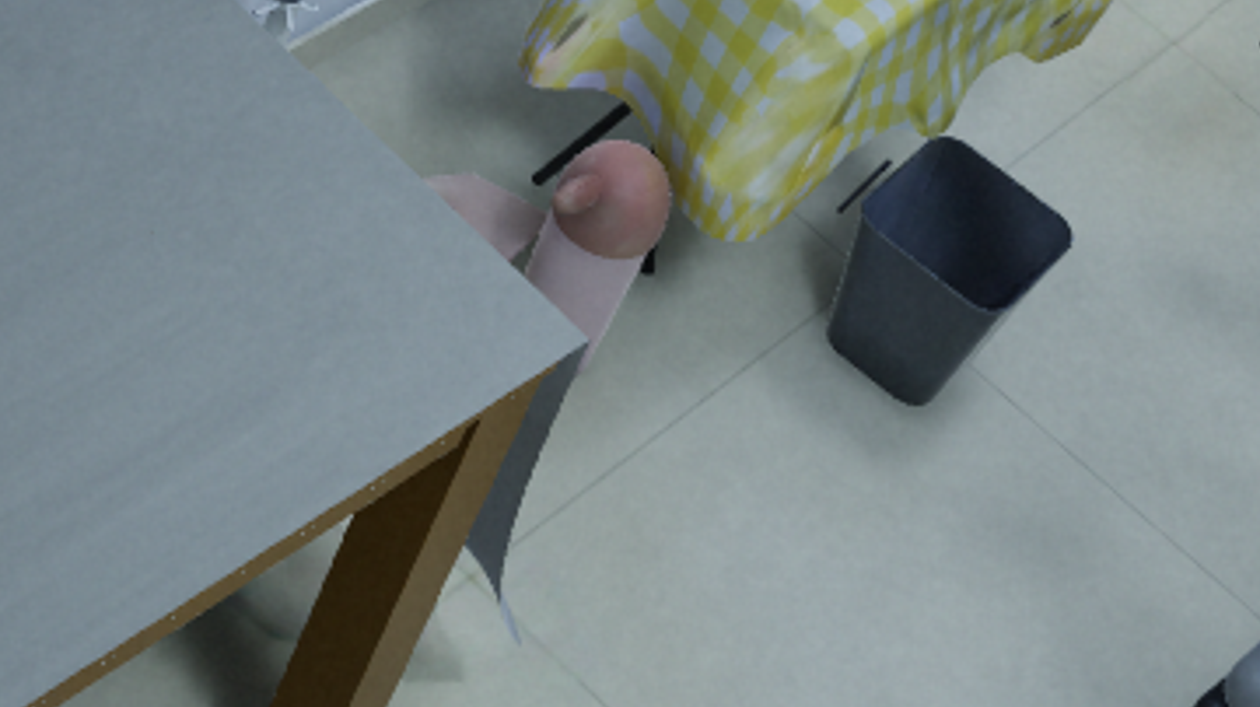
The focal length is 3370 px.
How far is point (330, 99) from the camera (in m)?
3.30
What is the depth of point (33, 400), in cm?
291.7
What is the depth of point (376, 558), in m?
3.35
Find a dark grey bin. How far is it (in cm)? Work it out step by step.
Position in the image: (911, 239)
Opposite edges: (849, 360), (1007, 175)
Apparent size = √((1007 − 849)² + (360 − 175)²) = 243 px
True size ≈ 31.3 cm
Depth = focal length × true size ÷ apparent size = 3370 × 31.3 ÷ 243 = 434.1 cm
